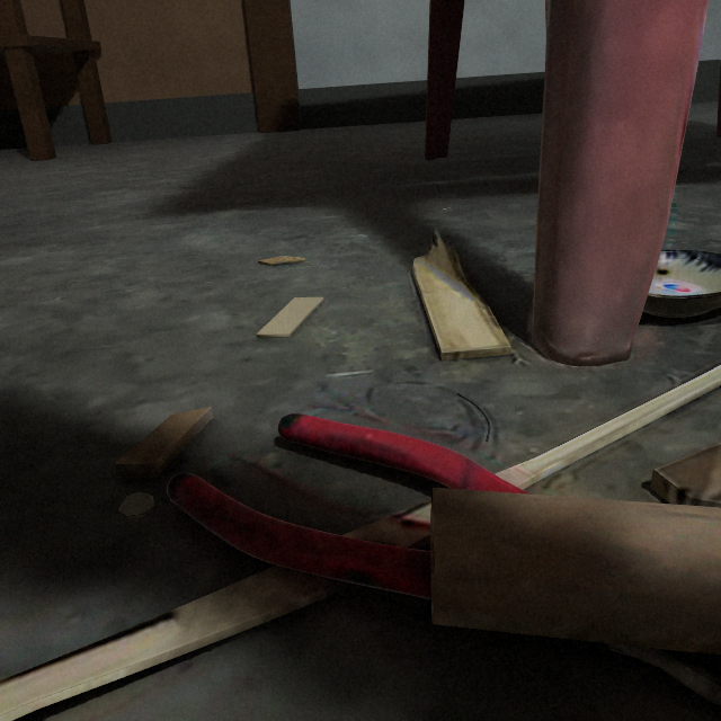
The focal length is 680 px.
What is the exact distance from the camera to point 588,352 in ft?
1.176

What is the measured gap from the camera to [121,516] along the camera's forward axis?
0.263 metres

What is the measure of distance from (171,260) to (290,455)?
39.1cm

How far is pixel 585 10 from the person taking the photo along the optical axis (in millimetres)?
320

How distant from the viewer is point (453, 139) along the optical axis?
1470 mm

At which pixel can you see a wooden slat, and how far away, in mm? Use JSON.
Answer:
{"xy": [637, 559], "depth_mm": 184}

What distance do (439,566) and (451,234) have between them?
510 mm

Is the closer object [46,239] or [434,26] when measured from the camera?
[46,239]

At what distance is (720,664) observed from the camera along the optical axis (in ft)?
0.556

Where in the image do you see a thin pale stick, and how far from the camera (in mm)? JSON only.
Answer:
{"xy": [61, 675], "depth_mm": 178}

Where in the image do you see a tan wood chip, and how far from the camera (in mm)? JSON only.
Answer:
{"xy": [276, 326], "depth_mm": 439}

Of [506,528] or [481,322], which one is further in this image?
[481,322]

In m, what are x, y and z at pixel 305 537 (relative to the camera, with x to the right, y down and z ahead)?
(-0.017, 0.055, 0.212)

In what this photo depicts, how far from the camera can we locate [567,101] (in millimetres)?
334

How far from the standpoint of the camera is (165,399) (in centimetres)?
35.7

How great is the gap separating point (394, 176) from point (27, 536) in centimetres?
86.4

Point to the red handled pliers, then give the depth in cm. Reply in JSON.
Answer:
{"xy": [364, 558], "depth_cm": 20.3}

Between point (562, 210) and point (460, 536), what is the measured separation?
213 millimetres

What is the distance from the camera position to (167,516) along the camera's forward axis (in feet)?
0.855

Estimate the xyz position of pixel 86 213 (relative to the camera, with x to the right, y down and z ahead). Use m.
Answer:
(-0.363, -0.195, 0.906)

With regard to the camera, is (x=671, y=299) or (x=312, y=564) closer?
(x=312, y=564)

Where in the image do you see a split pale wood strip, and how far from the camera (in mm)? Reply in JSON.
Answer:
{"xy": [454, 300], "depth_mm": 457}
